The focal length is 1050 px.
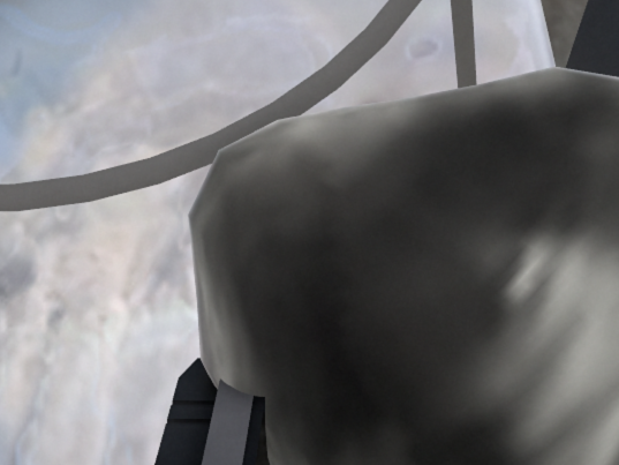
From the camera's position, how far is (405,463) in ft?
0.480

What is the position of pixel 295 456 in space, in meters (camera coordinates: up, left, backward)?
(-0.030, 0.002, -0.142)

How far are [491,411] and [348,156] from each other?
38 millimetres

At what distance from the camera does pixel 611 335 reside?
0.447 feet

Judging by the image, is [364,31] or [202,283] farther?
[364,31]

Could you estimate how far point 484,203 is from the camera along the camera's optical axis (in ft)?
0.428

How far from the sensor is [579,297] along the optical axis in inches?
5.23

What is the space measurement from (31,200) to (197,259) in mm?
39

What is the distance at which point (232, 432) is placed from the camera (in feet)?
0.444

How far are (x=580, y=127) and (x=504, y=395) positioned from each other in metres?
0.036

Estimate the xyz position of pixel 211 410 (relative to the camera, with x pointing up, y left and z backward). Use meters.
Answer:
(-0.024, 0.013, -0.146)

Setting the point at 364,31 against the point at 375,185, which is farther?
the point at 364,31

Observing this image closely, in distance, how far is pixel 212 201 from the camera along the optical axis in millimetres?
141

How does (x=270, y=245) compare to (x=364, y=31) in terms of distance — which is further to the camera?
(x=364, y=31)

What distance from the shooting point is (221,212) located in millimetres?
141

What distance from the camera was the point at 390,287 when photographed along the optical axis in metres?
0.133

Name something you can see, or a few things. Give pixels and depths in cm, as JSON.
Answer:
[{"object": "wire ring stand", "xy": [183, 160], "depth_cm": 17.0}]

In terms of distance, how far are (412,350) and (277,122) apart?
0.114 ft
